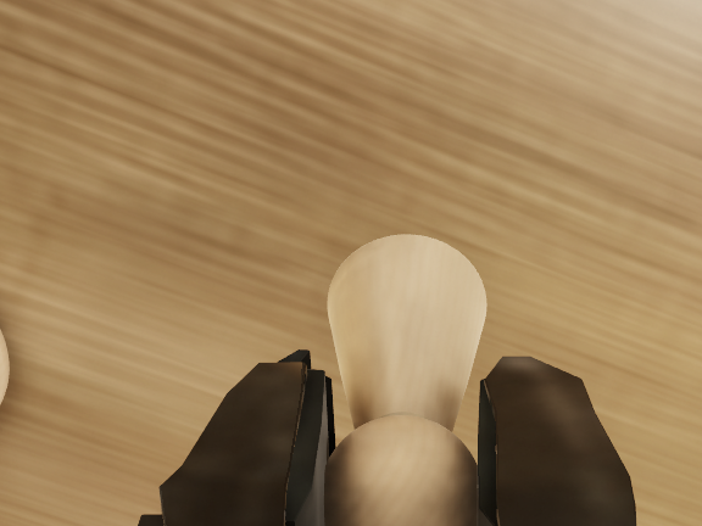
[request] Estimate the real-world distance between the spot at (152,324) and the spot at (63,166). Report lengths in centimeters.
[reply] 3.4
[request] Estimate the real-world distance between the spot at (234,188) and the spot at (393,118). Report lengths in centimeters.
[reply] 3.1
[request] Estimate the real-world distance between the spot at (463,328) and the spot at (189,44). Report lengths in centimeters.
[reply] 8.0
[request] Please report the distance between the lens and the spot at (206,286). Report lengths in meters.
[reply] 0.276
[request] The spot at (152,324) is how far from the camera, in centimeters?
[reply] 28.0
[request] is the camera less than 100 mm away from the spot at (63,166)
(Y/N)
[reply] N
